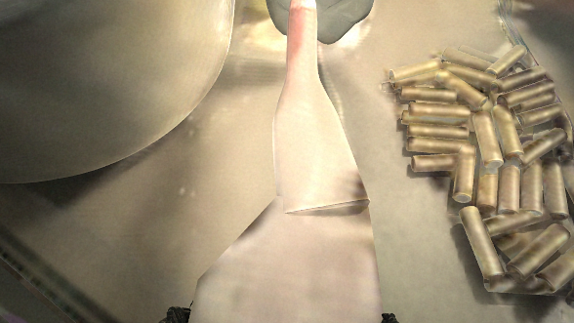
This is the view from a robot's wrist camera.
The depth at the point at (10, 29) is 10.9 centimetres.
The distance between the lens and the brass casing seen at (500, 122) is 18.9 centimetres.
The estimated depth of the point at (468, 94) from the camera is 21.2 centimetres.
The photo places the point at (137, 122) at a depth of 17.4 centimetres.
